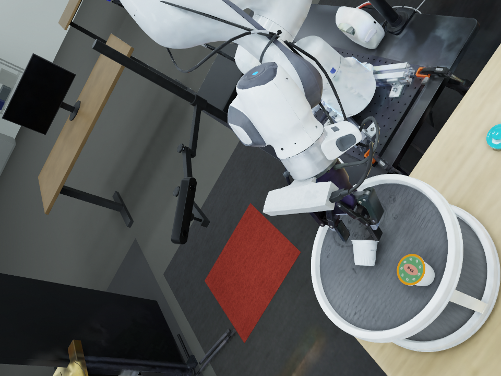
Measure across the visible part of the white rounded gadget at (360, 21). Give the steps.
Actual size: about 10.2 cm
Endpoints: (350, 39), (367, 12)
Size in pixels = sqrt((367 - 350)^2 + (39 - 12)^2) = 32 px
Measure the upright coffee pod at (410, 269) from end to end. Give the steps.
Actual size: about 5.8 cm
Endpoints: (400, 259), (427, 285)
Size in pixels = sqrt((427 - 400)^2 + (285 - 259)^2) = 37 px
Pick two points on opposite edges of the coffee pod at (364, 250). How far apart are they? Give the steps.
Actual size: about 4.5 cm
Endpoints: (363, 265), (365, 240)
Size in pixels = sqrt((365 - 363)^2 + (265 - 240)^2) = 25 px
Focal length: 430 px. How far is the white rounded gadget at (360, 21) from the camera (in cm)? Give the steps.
Distance from the camera = focal length * actual size / size in pixels = 430 * 10.2 / 32 = 137.1 cm
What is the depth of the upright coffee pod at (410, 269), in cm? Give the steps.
Distance from the camera = focal length * actual size / size in pixels = 430 * 5.8 / 37 = 67.4 cm
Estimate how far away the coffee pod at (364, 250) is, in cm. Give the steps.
Distance from the camera = focal length * actual size / size in pixels = 430 * 4.5 / 25 = 77.4 cm
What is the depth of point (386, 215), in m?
0.796
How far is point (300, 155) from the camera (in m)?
0.652
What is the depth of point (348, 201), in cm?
71.2
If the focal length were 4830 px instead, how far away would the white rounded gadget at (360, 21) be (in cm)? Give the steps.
Distance from the camera = focal length * actual size / size in pixels = 4830 * 10.2 / 32 = 1539.6 cm
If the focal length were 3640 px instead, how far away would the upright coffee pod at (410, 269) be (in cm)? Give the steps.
Distance from the camera = focal length * actual size / size in pixels = 3640 * 5.8 / 37 = 570.6 cm
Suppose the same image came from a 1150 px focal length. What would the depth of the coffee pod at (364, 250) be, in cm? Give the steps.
Distance from the camera = focal length * actual size / size in pixels = 1150 * 4.5 / 25 = 207.0 cm
